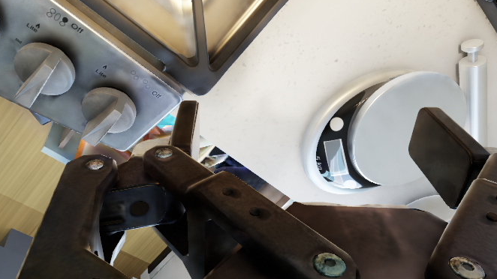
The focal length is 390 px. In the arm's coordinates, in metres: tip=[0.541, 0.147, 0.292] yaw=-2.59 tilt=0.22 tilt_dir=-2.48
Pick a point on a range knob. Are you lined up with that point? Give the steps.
Range knob: at (52, 69)
Spot straight below the gripper: (200, 3)
Offset right in the image ≈ -0.137 m
Offset up in the image ≈ -0.038 m
Image right, in the arm's axes = (cos(yaw), sin(yaw)) = (cos(-2.59), sin(-2.59)) = (-0.852, -0.524)
Image up, in the arm's axes = (-sin(yaw), cos(yaw)) = (0.524, -0.852)
Move = offset right · image right + offset up · image up = -0.137 · (-0.852, -0.524) + (-0.038) · (0.524, -0.852) = (0.097, 0.104) m
Goal = tip + move = (0.541, 0.147) + (0.097, 0.104) = (0.638, 0.251) m
Length of the move = √(0.097² + 0.104²) = 0.142 m
Lined up (within 0.02 m)? 0.142 ≥ 0.02, so no
